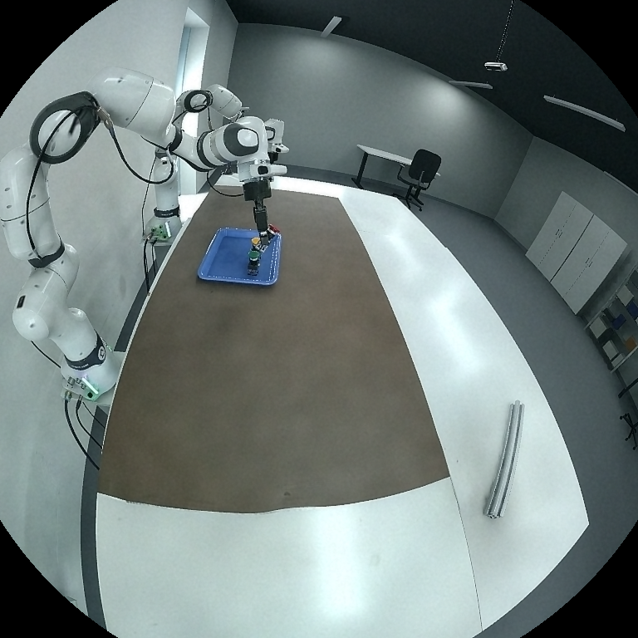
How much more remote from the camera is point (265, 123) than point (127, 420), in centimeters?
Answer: 56.8
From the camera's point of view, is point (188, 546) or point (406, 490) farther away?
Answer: point (406, 490)
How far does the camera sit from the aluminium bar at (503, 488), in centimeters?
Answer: 44.1
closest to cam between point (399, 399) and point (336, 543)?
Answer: point (336, 543)
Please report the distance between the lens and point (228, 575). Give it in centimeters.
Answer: 28.5
